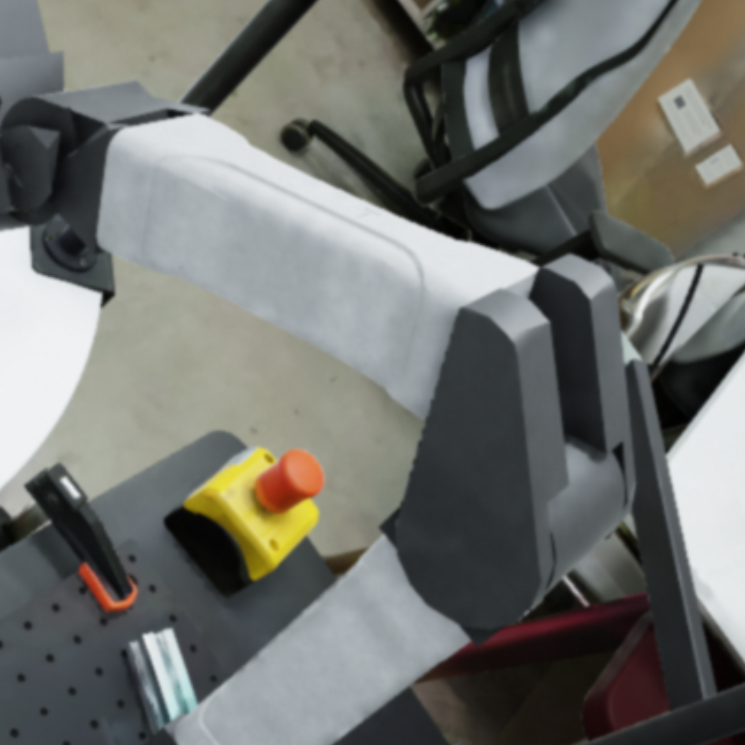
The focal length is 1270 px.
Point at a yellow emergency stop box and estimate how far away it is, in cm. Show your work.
Position in the image: (228, 555)
Opposite edges: (206, 478), (279, 563)
Span in the image = sqrt((279 - 206)^2 + (563 - 478)^2) = 112 px
True span: about 8.5 cm
Distance from the camera = focal length * true span / span in the image = 1270 * 8.5 / 112 = 96.4 cm
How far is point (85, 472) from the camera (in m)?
1.991
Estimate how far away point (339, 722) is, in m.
0.578
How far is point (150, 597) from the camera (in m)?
0.883
